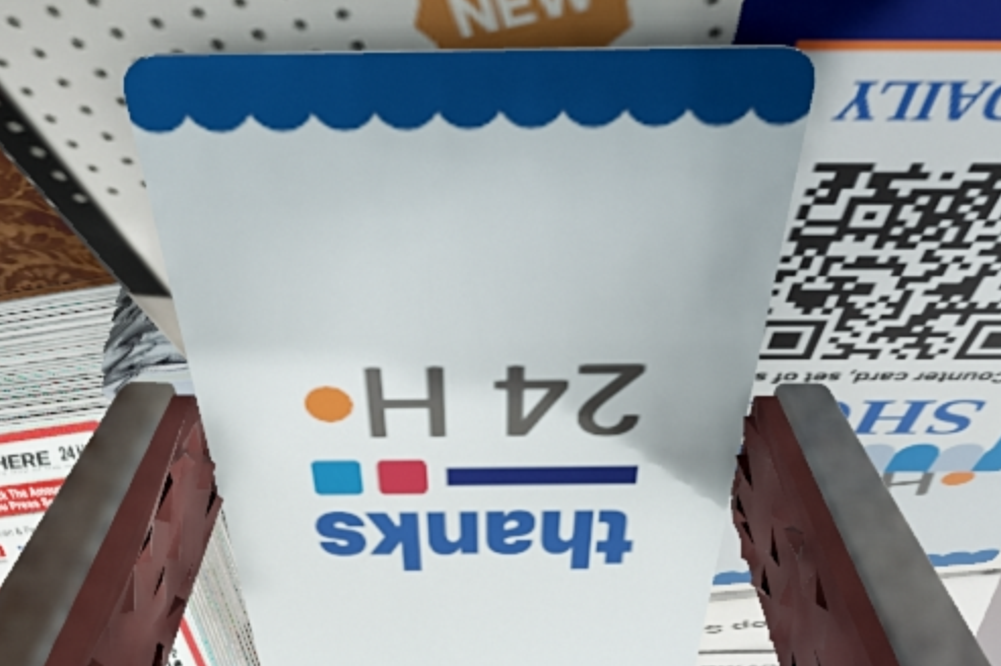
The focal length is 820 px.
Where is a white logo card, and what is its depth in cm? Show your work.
Pixel: (429, 323)
Opposite edges: (191, 377), (757, 369)
Span in the image = sqrt((757 - 191)^2 + (377 - 369)^2) = 566 px
Real span: about 5.4 cm
Depth = focal length * real span / span in the image = 820 * 5.4 / 566 = 7.8 cm
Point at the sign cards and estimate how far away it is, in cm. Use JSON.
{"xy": [92, 376], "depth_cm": 35.7}
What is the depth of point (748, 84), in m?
0.064
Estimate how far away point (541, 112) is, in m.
0.066
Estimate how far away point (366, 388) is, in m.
0.080
